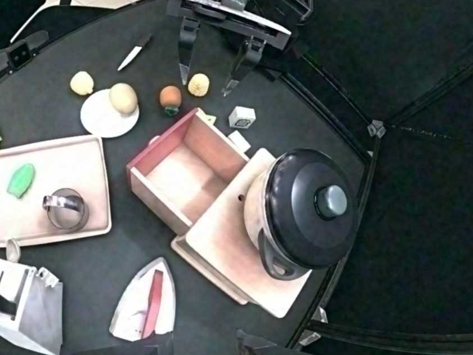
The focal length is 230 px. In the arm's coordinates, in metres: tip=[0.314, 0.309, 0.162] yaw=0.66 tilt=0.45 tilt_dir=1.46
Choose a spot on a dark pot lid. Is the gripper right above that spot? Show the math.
Dark pot lid: pixel (303, 203)
Where the gripper would land: (164, 289)
Gap right in the image ≈ 0.095 m
Gap up in the image ≈ 0.086 m
Image right, in the arm's axes = (cos(yaw), sin(yaw)) = (cos(0.66), sin(0.66)) = (0.790, 0.613)
Image up, in the arm's axes = (-sin(yaw), cos(yaw)) = (-0.613, 0.790)
Move = gap right × image right + gap up × image up = 0.095 × (0.790, 0.613) + 0.086 × (-0.613, 0.790) = (0.022, 0.126) m
New position = tip + move = (0.314, 0.309) + (0.022, 0.126) = (0.336, 0.435) m
Length of the move = √(0.022² + 0.126²) = 0.128 m
Lined up (within 0.02 m)? 0.128 ≥ 0.02, so no
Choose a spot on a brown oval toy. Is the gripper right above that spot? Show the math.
Brown oval toy: pixel (119, 100)
Where the gripper would land: (164, 289)
Gap right in the image ≈ -0.090 m
Gap up in the image ≈ 0.259 m
Image right, in the arm's axes = (cos(yaw), sin(yaw)) = (cos(0.66), sin(0.66)) = (0.790, 0.613)
Image up, in the arm's axes = (-sin(yaw), cos(yaw)) = (-0.613, 0.790)
Move = gap right × image right + gap up × image up = -0.090 × (0.790, 0.613) + 0.259 × (-0.613, 0.790) = (-0.230, 0.149) m
New position = tip + move = (0.314, 0.309) + (-0.230, 0.149) = (0.084, 0.458) m
Length of the move = √((-0.230)² + 0.149²) = 0.274 m
Lined up (within 0.02 m)? 0.274 ≥ 0.02, so no
